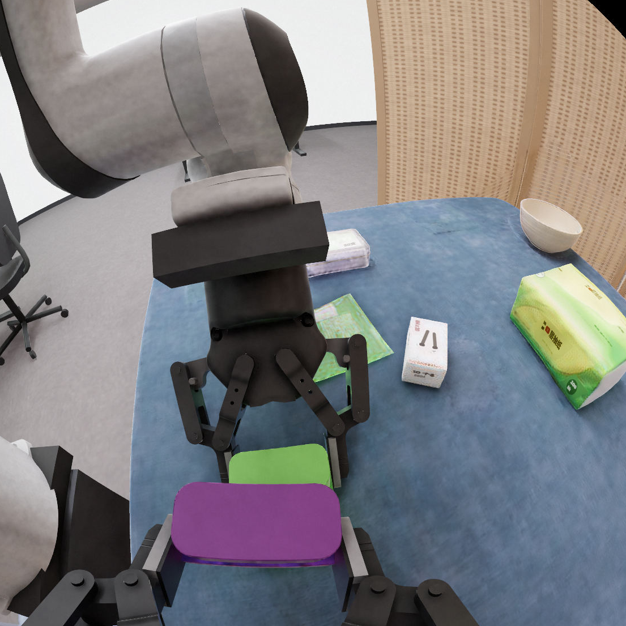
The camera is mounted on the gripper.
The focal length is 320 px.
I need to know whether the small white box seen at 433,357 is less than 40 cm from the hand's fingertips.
Yes

